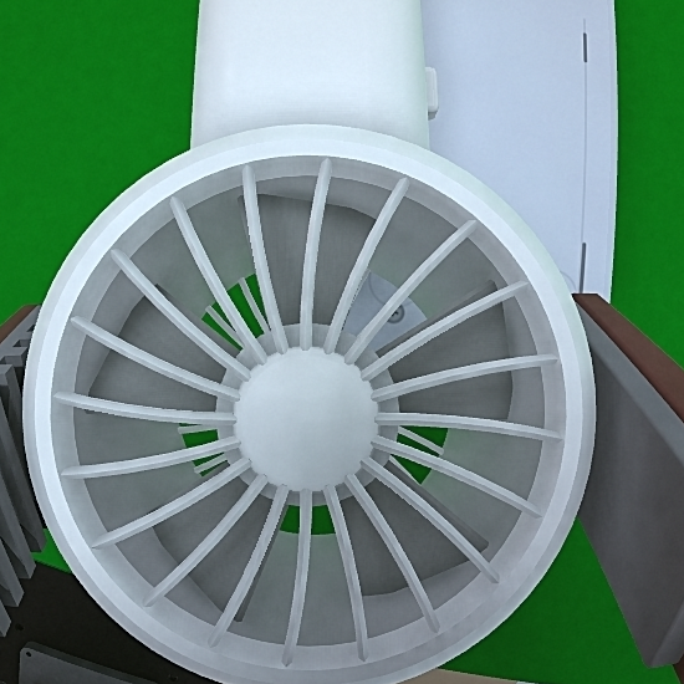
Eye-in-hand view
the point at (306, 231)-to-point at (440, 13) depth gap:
0.063 m
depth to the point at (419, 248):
0.076 m
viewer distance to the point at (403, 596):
0.066 m
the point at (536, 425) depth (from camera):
0.062 m
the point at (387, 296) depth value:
0.135 m
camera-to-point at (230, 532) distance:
0.066 m
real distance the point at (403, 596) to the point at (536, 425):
0.024 m
